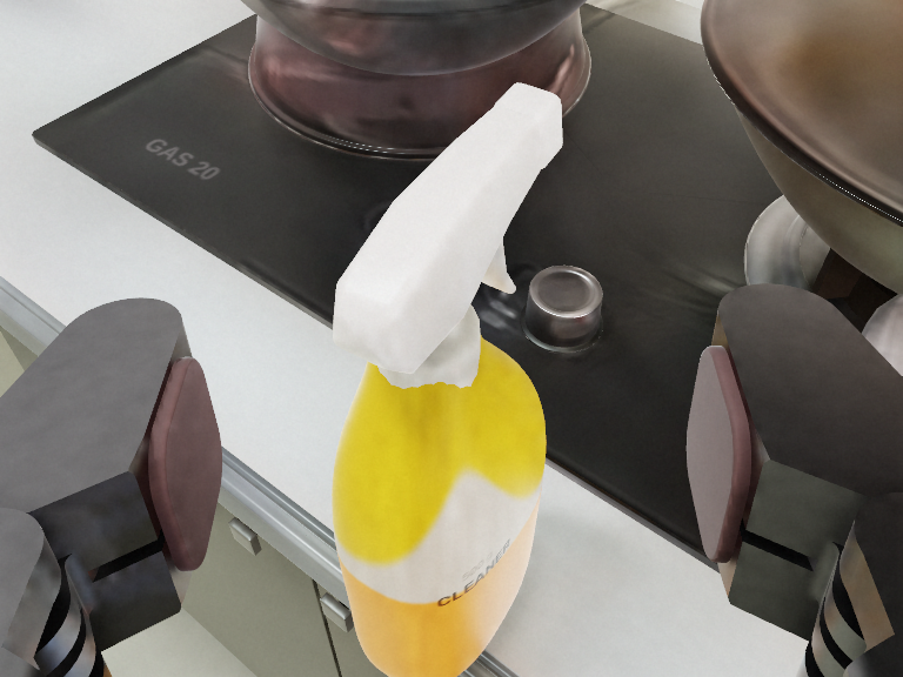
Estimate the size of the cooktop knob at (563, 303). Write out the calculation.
Real span ≈ 4.7 cm
Edges: (557, 346), (570, 265)
Span in the image = √((570 - 557)² + (346 - 265)²) = 82 px
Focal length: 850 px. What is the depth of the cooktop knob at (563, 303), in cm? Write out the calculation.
Depth = focal length × real span / span in the image = 850 × 4.7 / 82 = 48.7 cm
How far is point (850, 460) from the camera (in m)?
0.12
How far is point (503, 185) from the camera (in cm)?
22.0
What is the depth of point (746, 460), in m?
0.12
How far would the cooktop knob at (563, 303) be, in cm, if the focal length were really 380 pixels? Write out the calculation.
Depth = focal length × real span / span in the image = 380 × 4.7 / 82 = 21.8 cm
